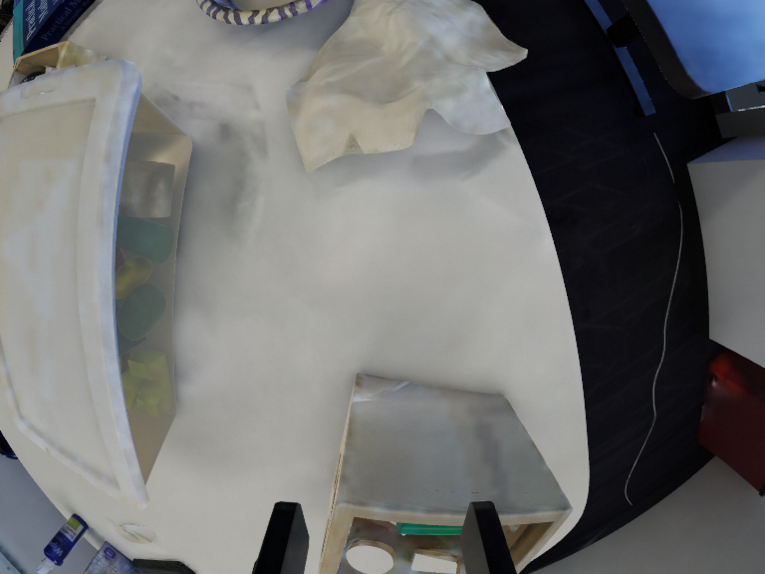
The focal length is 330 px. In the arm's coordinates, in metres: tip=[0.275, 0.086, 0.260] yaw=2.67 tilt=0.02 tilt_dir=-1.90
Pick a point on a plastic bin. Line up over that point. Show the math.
Plastic bin: at (137, 217)
Where the gripper would land: (383, 316)
Error right in the image ≈ -0.163 m
Error up in the image ≈ 0.086 m
Image right, in the arm's axes = (cos(yaw), sin(yaw)) = (cos(2.67), sin(2.67)) = (-0.891, 0.454)
Image up, in the arm's axes = (-sin(yaw), cos(yaw)) = (-0.454, -0.891)
Move = error right × image right + error up × image up = -0.163 × (-0.891, 0.454) + 0.086 × (-0.454, -0.891) = (0.106, -0.151) m
New position = tip + move = (0.275, 0.086) + (0.106, -0.151) = (0.381, -0.065) m
Length of the move = √(0.106² + (-0.151)²) = 0.184 m
Lined up to begin with (within 0.02 m)? 0.184 ≥ 0.02, so no
